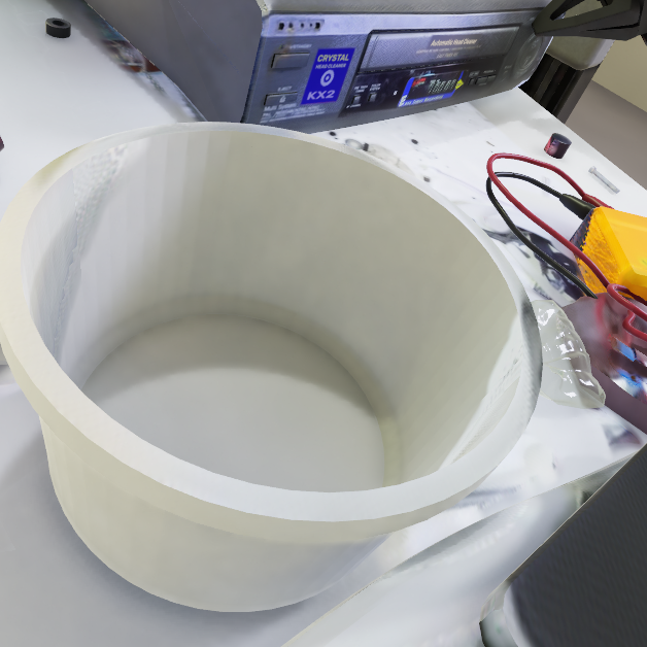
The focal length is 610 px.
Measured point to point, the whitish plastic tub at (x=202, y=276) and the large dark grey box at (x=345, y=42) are 18.8 centimeters apart.
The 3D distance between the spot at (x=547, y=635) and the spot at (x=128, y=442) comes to 8.4 centimeters.
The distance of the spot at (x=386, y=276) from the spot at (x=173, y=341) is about 9.1 centimeters.
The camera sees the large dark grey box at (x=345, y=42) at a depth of 35.1 centimeters.
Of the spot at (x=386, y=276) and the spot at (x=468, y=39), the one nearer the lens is the spot at (x=386, y=276).
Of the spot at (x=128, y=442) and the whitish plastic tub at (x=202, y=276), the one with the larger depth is the whitish plastic tub at (x=202, y=276).
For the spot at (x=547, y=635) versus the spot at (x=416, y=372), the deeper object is the spot at (x=416, y=372).
